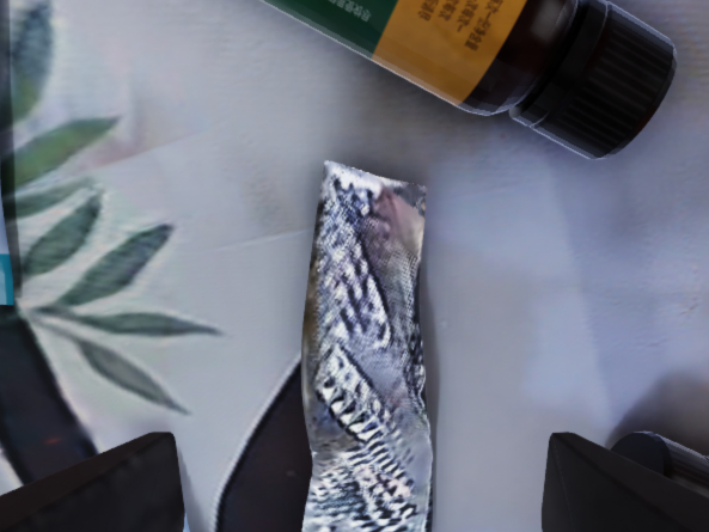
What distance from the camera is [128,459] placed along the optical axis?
6.2cm

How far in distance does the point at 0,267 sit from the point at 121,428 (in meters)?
0.040

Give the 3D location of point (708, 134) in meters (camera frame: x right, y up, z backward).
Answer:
(0.062, 0.023, -0.103)

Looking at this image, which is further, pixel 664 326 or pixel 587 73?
pixel 664 326

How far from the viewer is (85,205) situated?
0.365 ft

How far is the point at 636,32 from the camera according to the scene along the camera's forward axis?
8.0cm

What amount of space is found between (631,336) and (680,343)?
0.010 m

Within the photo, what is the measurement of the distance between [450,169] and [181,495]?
0.067m

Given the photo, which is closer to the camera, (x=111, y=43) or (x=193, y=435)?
(x=111, y=43)

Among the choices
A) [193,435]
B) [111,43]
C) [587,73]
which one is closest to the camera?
[587,73]

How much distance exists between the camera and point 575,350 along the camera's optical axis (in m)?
0.118

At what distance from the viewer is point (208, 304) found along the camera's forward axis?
11.7 centimetres

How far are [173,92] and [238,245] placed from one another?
0.094 ft

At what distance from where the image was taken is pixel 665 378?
0.119 m

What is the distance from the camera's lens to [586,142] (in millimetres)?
86

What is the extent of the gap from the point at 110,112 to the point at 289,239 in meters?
0.037

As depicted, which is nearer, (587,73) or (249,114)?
(587,73)

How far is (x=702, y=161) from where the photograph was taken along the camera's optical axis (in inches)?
4.11

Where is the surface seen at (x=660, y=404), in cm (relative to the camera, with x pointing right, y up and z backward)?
(6.3, -2.8, -12.1)

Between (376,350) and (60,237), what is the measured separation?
0.062 metres

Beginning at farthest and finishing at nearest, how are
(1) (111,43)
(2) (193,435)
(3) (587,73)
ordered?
(2) (193,435) > (1) (111,43) > (3) (587,73)

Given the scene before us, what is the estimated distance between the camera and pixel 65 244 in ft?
0.374

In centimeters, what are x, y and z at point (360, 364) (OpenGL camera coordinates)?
(0.1, -1.6, -10.1)
